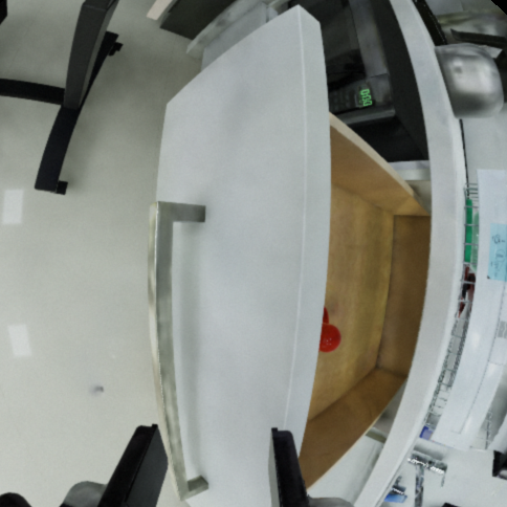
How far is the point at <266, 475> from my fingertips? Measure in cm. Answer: 7.2
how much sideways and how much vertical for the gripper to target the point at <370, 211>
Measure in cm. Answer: 22.9 right / 11.7 up
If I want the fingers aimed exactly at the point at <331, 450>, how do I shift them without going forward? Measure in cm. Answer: 13.0 right / 22.3 down
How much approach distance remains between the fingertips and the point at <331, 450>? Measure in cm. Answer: 18.3
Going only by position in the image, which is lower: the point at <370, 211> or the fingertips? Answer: the fingertips
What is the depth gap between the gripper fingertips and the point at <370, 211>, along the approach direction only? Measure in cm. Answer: 35.9
